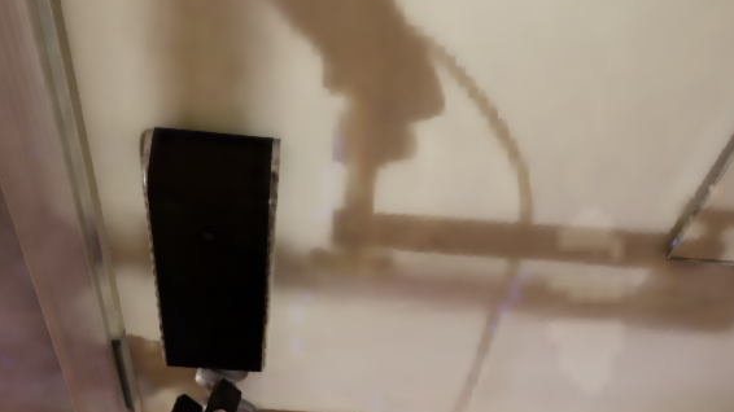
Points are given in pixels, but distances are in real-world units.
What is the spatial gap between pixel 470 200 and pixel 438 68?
9.2cm

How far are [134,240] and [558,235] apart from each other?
0.264 m

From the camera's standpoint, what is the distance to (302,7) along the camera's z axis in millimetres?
290

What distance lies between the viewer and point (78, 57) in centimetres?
30.5

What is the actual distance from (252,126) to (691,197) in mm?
258

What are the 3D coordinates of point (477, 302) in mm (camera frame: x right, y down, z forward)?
(76, 66, 436)

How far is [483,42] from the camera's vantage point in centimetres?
30.5

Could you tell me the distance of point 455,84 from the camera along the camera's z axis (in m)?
0.320

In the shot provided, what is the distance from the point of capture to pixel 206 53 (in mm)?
305

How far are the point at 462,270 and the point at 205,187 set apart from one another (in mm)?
180

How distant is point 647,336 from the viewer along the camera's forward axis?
46.6 centimetres

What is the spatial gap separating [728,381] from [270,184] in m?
0.411

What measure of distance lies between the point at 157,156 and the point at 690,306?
0.367 meters

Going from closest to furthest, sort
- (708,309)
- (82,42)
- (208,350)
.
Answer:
(82,42) < (208,350) < (708,309)

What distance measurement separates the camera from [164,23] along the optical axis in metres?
0.294

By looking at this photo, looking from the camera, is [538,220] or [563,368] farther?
[563,368]

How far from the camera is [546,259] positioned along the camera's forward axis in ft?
1.341

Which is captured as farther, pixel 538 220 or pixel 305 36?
pixel 538 220

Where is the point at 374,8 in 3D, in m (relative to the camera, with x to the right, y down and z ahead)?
(0.003, -0.092, 0.292)

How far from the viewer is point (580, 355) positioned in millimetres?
481

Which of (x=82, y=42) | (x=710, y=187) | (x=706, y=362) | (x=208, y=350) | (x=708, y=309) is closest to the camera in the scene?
(x=82, y=42)

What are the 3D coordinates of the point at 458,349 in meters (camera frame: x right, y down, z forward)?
(0.068, 0.107, 0.472)
